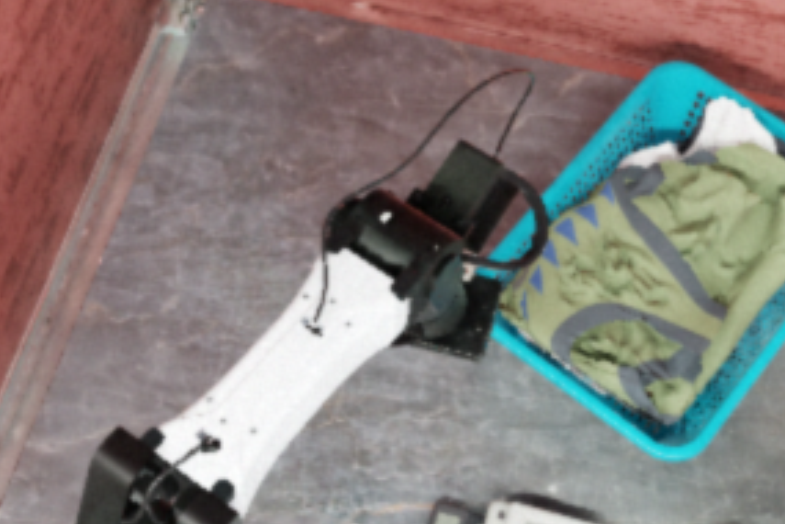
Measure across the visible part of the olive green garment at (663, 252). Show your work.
Real size ≈ 19.9 cm
Edges: (589, 193), (751, 322)
Apparent size = √((751 − 589)² + (322 − 193)²) = 207 px
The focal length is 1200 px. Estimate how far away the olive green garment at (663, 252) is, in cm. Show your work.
Depth = focal length × real size / apparent size = 1200 × 19.9 / 207 = 115.4 cm
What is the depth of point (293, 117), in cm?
130.4
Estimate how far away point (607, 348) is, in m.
1.102
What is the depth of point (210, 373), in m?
1.193
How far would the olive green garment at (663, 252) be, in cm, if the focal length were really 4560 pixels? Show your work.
Depth = focal length × real size / apparent size = 4560 × 19.9 / 207 = 438.4 cm
